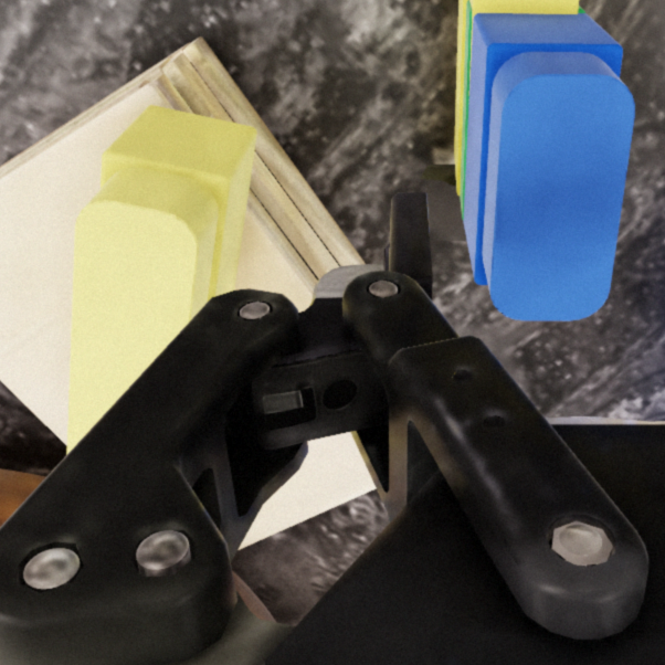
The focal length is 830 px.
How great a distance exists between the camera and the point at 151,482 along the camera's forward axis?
9.1cm

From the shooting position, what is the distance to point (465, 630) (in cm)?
7.5

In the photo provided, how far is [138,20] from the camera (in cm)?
28.2

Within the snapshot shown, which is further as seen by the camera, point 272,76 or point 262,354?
point 272,76

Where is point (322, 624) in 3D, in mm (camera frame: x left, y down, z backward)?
(1, 26, -78)

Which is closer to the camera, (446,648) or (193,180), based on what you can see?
(446,648)

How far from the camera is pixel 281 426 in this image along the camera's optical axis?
12.4 cm

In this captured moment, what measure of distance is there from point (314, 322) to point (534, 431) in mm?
48

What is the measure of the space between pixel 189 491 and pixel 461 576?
0.03 m

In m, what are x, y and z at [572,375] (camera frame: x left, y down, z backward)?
(-0.101, 0.018, -0.344)

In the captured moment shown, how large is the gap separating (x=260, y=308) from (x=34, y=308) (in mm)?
181

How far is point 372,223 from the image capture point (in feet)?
1.03

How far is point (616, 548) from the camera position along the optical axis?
73 mm

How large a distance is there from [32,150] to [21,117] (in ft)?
0.13

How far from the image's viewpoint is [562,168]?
0.18 m

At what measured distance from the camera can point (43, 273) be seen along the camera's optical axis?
27.1 centimetres

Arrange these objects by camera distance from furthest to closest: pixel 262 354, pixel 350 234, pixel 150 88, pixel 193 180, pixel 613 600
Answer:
1. pixel 350 234
2. pixel 150 88
3. pixel 193 180
4. pixel 262 354
5. pixel 613 600
